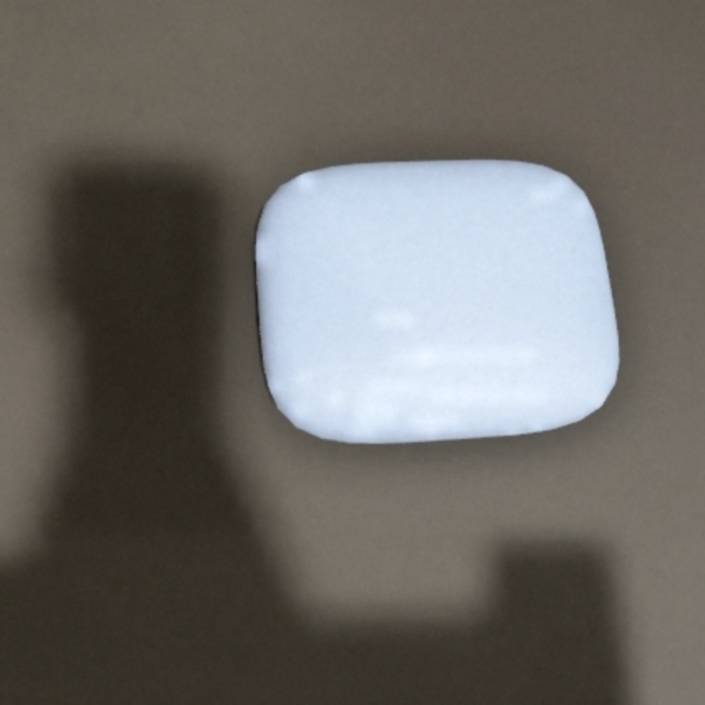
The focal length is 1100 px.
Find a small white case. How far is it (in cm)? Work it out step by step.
Location: (477, 245)
Endpoints: (259, 311), (610, 288)
Size in pixels = sqrt((610 - 259)**2 + (311 - 288)**2) = 352 px
Actual size ~ 5.8 cm
Distance = focal length * actual size / size in pixels = 1100 * 5.8 / 352 = 18.1 cm
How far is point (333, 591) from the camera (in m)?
0.175
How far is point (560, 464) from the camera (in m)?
0.185
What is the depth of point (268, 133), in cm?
19.7
